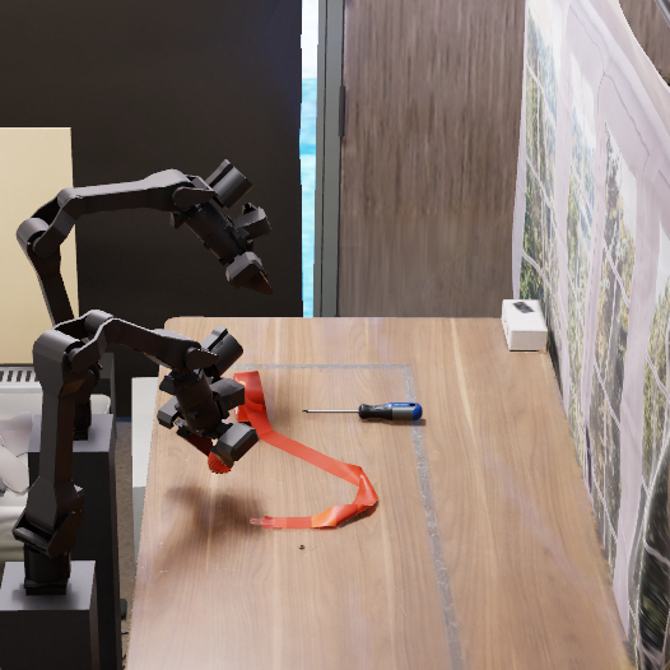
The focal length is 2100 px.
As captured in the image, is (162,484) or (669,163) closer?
(669,163)

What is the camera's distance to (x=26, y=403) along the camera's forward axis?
505.0cm

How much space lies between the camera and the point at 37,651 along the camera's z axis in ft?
10.563

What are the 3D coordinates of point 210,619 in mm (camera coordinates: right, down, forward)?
(-187, 428, 3165)

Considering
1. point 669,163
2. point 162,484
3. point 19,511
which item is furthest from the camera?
point 19,511

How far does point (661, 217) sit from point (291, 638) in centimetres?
84.8

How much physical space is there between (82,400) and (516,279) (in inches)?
41.39

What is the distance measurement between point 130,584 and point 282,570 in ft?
5.370

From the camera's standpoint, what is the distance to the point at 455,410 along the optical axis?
12.435 feet

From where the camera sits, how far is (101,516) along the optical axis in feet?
12.129

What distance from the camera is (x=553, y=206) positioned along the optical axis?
3791 millimetres

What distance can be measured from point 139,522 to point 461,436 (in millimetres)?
1227

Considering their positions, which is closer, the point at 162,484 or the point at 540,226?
the point at 162,484

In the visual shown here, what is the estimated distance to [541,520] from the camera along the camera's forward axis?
3.442 meters

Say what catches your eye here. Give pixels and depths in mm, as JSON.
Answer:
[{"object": "red ribbon", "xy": [254, 395], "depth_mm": 3691}, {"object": "white power socket box", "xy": [517, 325], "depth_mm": 4010}]

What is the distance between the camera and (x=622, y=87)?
3103mm

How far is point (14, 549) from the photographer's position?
4.644 m

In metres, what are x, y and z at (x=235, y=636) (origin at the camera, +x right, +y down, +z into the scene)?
(-0.149, 0.447, 3.126)
